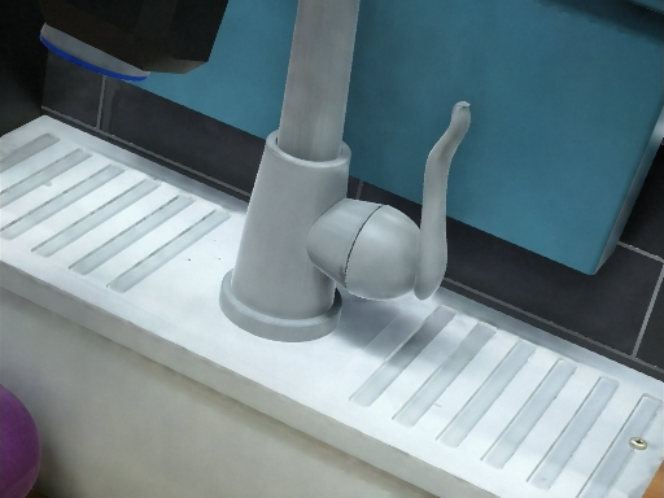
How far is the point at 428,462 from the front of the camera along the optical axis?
0.566 metres

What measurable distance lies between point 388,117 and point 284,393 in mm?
116

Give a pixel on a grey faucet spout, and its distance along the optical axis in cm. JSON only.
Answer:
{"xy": [322, 129], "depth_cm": 58.3}

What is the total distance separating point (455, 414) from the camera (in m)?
0.595

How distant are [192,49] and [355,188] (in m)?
0.280

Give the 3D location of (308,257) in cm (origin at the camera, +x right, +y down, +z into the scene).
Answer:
(-0.9, 0.3, 60.2)

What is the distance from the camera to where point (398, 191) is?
2.056ft

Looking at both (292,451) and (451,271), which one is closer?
(292,451)

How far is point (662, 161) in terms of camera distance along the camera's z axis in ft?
1.991

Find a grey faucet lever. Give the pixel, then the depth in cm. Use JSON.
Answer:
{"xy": [387, 267], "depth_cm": 58.4}

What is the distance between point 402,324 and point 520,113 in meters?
0.107

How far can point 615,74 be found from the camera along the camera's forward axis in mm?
562

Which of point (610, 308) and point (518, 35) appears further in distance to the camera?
point (610, 308)

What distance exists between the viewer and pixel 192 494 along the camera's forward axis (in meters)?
0.631

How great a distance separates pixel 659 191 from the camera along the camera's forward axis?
612 millimetres

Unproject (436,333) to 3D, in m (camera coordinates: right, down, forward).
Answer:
(0.043, 0.035, 0.643)

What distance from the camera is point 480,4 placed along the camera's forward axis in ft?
1.886

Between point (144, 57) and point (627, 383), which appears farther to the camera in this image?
point (627, 383)

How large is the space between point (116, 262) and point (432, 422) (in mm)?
148
